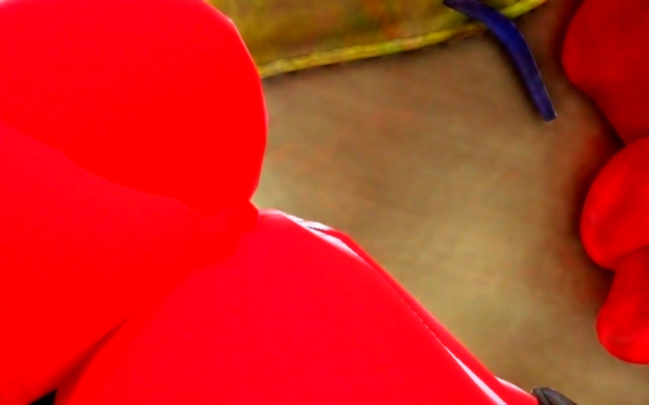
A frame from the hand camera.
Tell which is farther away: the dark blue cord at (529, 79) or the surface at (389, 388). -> the dark blue cord at (529, 79)
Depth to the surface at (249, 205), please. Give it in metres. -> around 0.078 m
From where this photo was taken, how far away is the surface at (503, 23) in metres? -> around 0.233 m
